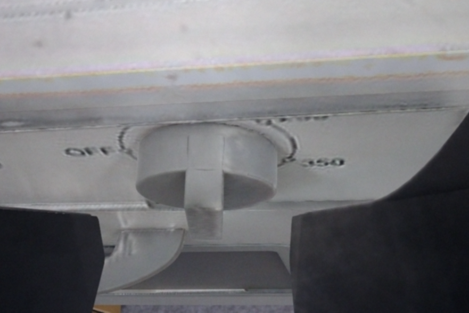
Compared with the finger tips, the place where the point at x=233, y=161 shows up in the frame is higher.
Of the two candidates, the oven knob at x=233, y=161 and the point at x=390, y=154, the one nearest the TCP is the oven knob at x=233, y=161.
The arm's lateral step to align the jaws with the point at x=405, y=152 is 0.06 m right.
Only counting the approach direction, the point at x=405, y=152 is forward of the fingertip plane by 0.06 m.
